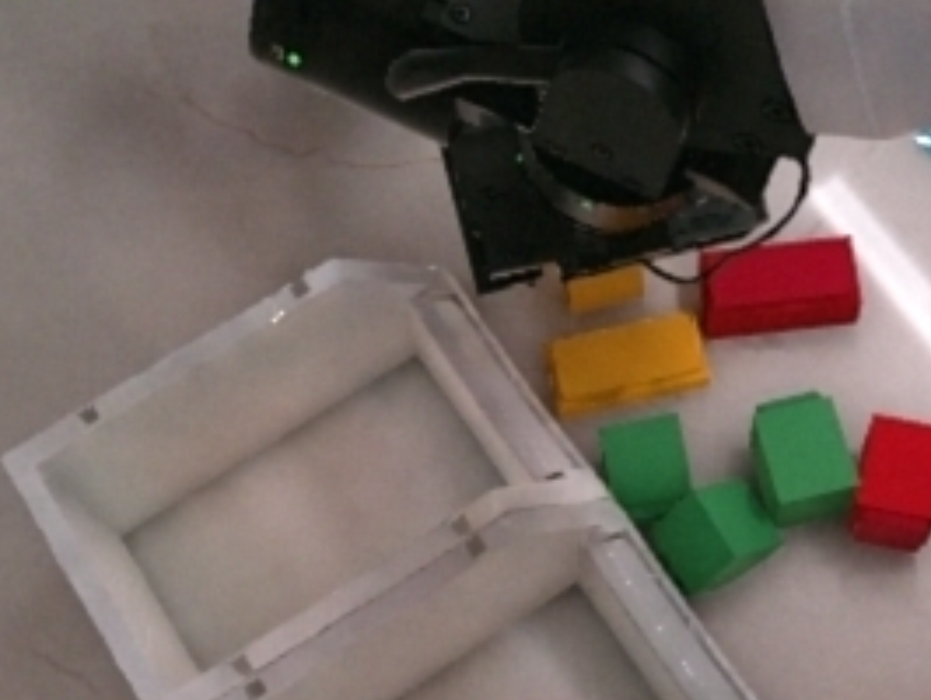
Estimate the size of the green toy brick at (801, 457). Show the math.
Real size ≈ 4.9 cm
Edges: (784, 399), (819, 517)
Size in the image = √((819 − 784)² + (517 − 399)²) = 123 px
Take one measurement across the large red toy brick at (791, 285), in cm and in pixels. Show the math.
Real size ≈ 6.4 cm
Edges: (700, 296), (856, 279)
Size in the image = √((856 − 700)² + (296 − 279)²) = 157 px
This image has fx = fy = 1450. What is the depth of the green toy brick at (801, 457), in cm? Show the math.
Distance = focal length × real size ÷ size in the image = 1450 × 4.9 ÷ 123 = 57.8 cm
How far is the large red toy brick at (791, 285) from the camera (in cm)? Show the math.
Distance = focal length × real size ÷ size in the image = 1450 × 6.4 ÷ 157 = 59.1 cm
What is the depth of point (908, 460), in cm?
55.8
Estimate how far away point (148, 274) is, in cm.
63.2
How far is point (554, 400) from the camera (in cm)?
60.6
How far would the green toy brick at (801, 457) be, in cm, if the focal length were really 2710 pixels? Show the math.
Distance = focal length × real size ÷ size in the image = 2710 × 4.9 ÷ 123 = 108.0 cm
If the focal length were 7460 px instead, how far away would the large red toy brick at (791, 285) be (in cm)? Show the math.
Distance = focal length × real size ÷ size in the image = 7460 × 6.4 ÷ 157 = 304.1 cm
